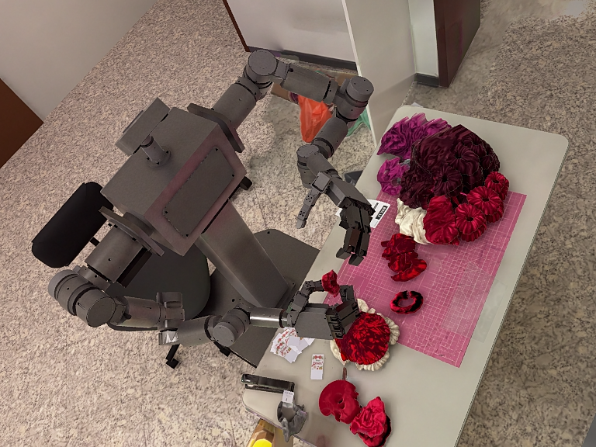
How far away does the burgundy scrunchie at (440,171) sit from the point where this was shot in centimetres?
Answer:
167 centimetres
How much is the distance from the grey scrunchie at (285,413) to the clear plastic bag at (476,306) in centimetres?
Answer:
63 centimetres
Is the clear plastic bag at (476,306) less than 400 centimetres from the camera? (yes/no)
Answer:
yes
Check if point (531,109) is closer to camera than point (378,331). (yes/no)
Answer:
no
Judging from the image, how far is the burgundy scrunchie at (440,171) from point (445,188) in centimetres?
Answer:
6 centimetres
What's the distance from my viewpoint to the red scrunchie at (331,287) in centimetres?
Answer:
135 centimetres
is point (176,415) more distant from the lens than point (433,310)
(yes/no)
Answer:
yes
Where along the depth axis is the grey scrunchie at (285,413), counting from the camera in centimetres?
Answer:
155 centimetres
